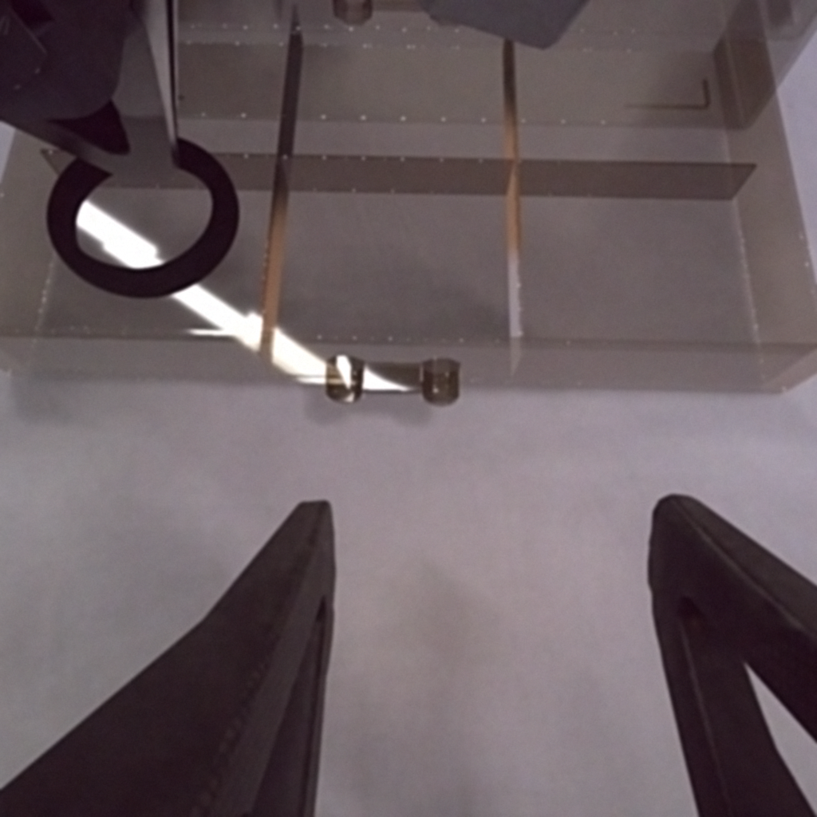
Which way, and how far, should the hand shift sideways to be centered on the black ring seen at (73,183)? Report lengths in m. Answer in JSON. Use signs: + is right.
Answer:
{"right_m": -0.098}
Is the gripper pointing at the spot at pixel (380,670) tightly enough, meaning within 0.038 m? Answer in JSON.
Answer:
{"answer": false}
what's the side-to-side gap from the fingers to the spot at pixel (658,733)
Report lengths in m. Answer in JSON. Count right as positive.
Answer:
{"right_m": 0.049}
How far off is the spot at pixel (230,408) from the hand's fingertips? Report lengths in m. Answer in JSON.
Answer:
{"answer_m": 0.111}
